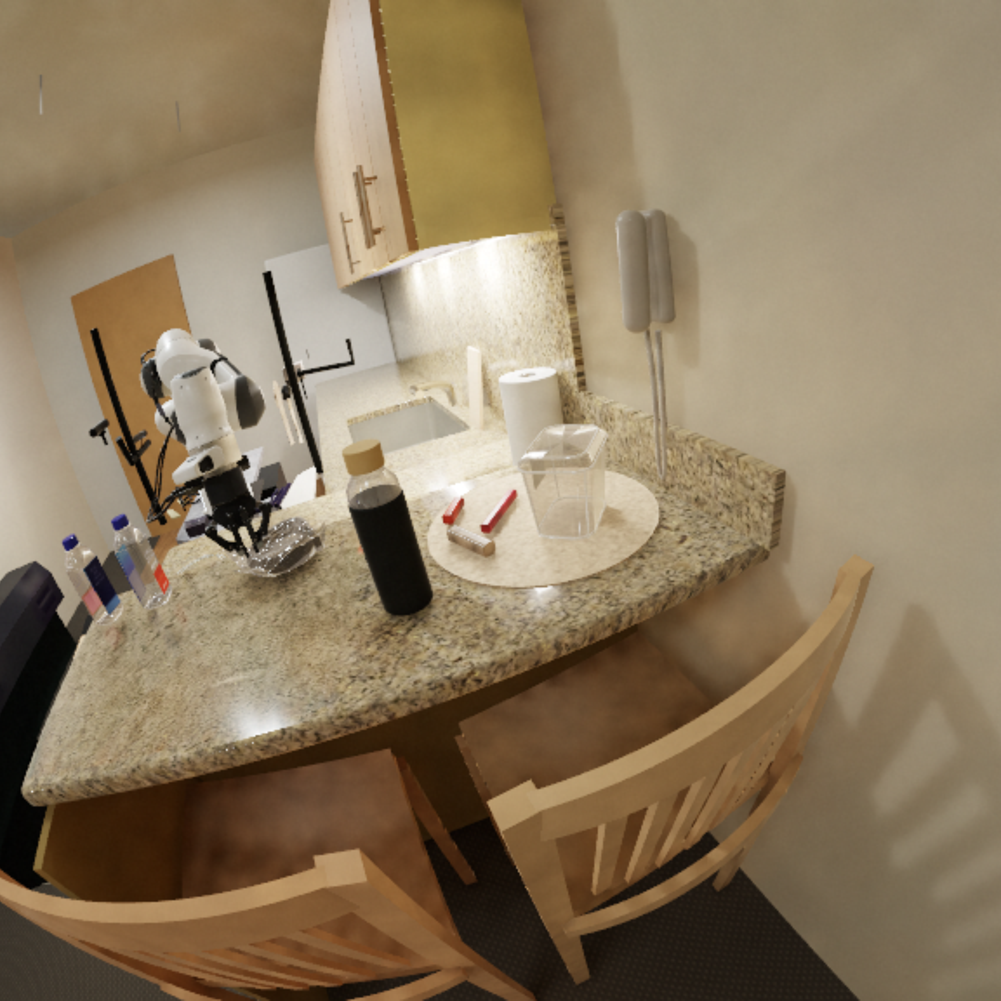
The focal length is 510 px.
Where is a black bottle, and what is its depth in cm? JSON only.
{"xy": [383, 548], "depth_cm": 60.9}
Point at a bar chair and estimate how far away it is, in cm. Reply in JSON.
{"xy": [560, 774], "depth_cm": 74.9}
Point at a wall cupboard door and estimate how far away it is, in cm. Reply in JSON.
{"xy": [384, 105], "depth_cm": 70.9}
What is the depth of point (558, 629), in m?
0.597
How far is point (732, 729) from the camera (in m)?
0.332
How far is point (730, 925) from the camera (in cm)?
85.7
